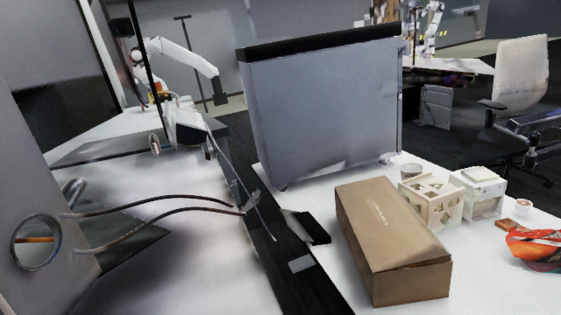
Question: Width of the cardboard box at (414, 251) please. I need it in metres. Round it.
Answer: 0.23

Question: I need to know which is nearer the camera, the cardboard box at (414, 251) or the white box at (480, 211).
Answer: cardboard box

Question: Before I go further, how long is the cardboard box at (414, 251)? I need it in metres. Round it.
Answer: 0.42

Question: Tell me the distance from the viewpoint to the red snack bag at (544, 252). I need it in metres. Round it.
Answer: 0.75

